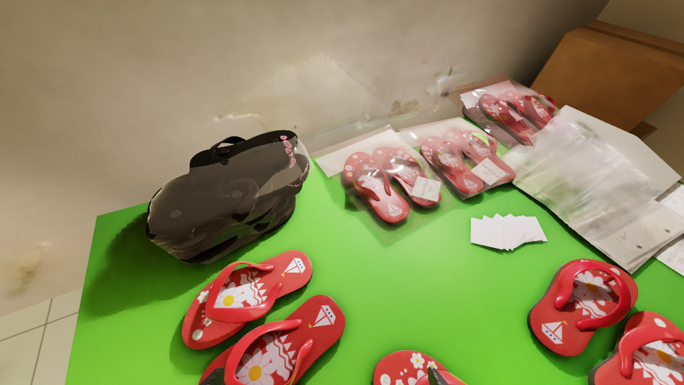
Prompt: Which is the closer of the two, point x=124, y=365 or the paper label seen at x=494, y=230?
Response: point x=124, y=365

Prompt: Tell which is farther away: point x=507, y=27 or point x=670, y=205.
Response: point x=507, y=27

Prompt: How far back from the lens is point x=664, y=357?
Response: about 11.6 inches

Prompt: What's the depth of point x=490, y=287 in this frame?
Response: about 13.9 inches

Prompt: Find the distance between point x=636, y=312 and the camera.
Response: about 13.4 inches

